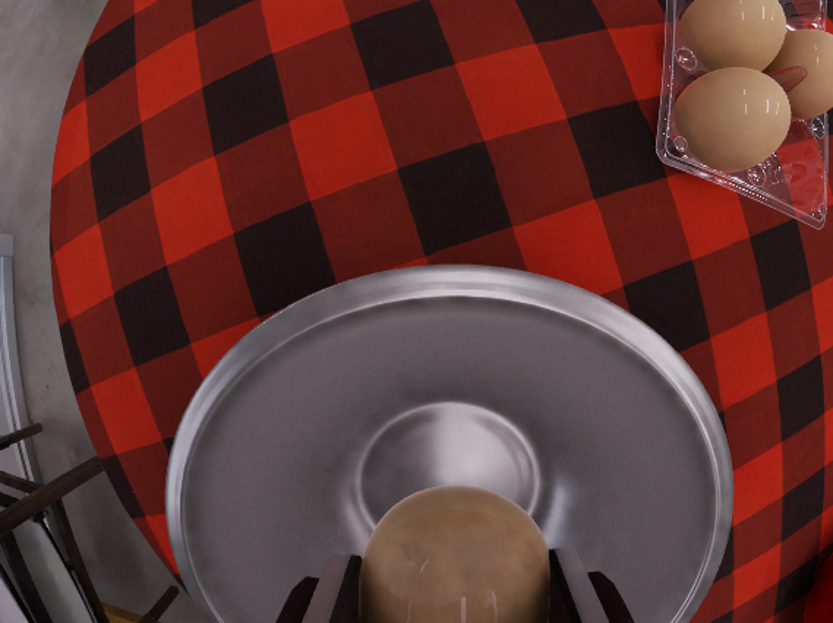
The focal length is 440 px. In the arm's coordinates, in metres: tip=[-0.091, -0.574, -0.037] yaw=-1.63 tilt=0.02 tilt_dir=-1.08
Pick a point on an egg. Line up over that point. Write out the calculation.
Egg: at (750, 13)
Going straight down, the gripper lands at: (452, 534)
Offset right in the image ≈ 0.120 m
Offset up in the image ≈ 0.178 m
Image right, in the arm's axes = (cos(yaw), sin(yaw)) = (cos(-1.63), sin(-1.63)) = (-0.059, -0.998)
Image up, in the arm's axes = (-sin(yaw), cos(yaw)) = (0.998, -0.059)
Move = offset right · image right + offset up · image up = 0.120 · (-0.059, -0.998) + 0.178 · (0.998, -0.059) = (0.171, -0.130) m
Goal = tip + move = (-0.091, -0.574) + (0.171, -0.130) = (0.080, -0.704) m
Length of the move = √(0.171² + (-0.130)²) = 0.215 m
Lined up before moving (within 0.02 m)? 0.215 ≥ 0.02, so no
